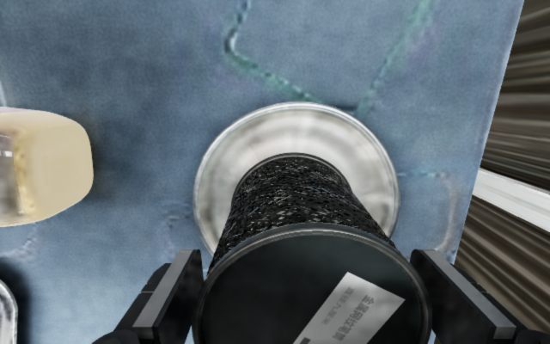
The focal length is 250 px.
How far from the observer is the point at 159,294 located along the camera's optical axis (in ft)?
0.243

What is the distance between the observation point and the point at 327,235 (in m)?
0.075

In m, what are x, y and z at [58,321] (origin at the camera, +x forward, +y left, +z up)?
(0.210, 0.183, -0.127)

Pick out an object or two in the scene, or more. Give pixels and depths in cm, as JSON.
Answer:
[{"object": "black mesh holder", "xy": [312, 299], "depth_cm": 8.4}]

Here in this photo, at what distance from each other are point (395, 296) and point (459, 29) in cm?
15.8

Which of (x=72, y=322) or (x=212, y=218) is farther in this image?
(x=72, y=322)

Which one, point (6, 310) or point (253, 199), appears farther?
point (6, 310)

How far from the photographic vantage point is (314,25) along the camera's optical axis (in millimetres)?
147

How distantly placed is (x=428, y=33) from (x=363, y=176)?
9.4 cm

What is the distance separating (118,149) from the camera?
16.8cm

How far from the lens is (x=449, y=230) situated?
18.5 cm

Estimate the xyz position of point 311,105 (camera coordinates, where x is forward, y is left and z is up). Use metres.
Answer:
(0.146, -0.022, 0.039)

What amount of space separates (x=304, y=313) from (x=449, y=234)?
0.516ft

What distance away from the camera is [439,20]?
14.6 cm

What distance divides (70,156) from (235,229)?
12.5 cm

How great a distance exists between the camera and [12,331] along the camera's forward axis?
191 millimetres

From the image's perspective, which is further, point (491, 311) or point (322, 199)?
point (322, 199)

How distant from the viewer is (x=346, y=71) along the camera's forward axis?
15.4 centimetres
